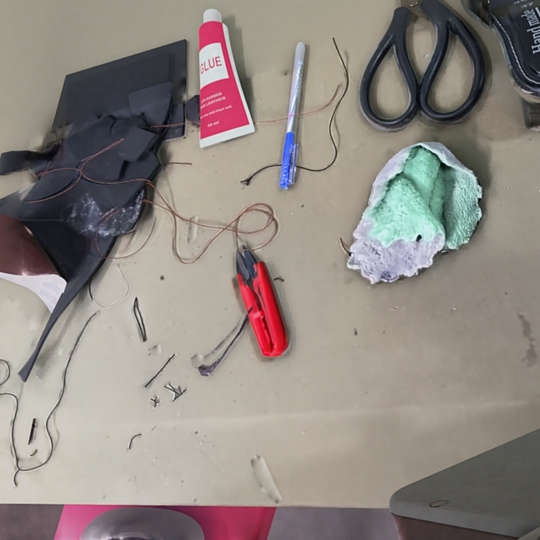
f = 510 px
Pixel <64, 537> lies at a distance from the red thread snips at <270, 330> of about 57 cm.
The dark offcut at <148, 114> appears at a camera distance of 54 cm.
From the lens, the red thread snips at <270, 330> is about 44 cm away.
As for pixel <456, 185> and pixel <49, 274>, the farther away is pixel <49, 274>.
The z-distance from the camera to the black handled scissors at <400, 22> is 46 cm.
